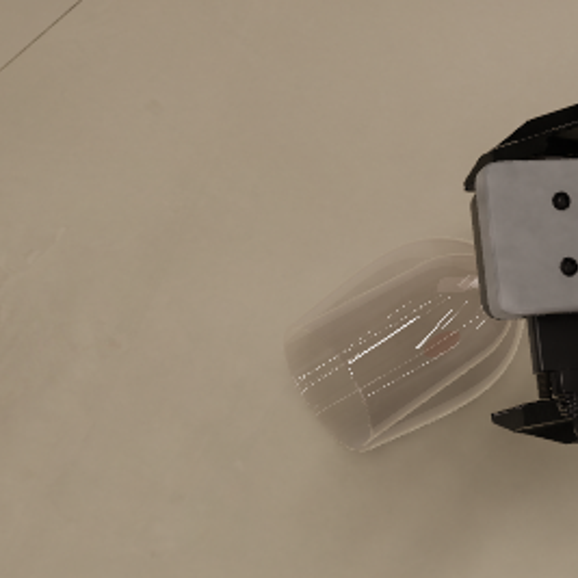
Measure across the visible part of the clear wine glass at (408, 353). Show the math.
True size ≈ 6.6 cm
Edge pixels: (355, 271), (448, 413)
Size in the image = √((448 − 355)² + (413 − 271)²) = 170 px
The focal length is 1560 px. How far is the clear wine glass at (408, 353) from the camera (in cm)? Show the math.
Depth = focal length × true size / size in the image = 1560 × 6.6 / 170 = 60.6 cm
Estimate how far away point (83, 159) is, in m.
0.693
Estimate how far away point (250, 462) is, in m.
0.620
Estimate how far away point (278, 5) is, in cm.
76.4
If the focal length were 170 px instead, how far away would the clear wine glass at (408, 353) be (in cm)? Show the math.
Depth = focal length × true size / size in the image = 170 × 6.6 / 170 = 6.6 cm
